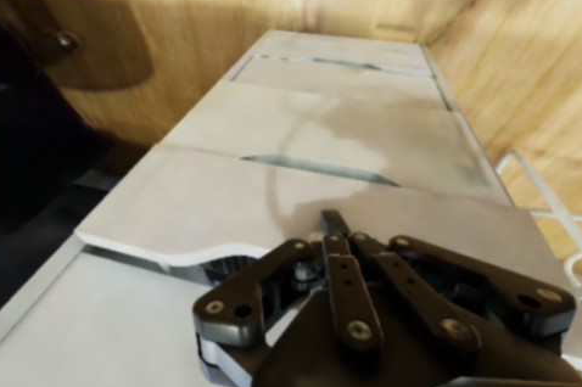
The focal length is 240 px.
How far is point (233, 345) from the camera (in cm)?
7.4
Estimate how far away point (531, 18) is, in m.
0.471
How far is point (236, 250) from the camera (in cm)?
16.9
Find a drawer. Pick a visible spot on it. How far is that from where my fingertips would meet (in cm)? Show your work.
Where the fingertips would meet: at (329, 223), depth: about 16.7 cm
Drawer: at (390, 62), depth: about 45.1 cm
Ahead = object depth - fingertip depth = 45.1 - 16.7 = 28.4 cm
Right of the fingertips: about 17.0 cm
Down from the fingertips: about -24.4 cm
Total distance = sqrt(ahead^2 + right^2 + down^2) = sqrt(28.4^2 + 17.0^2 + (-24.4)^2) = 41.1 cm
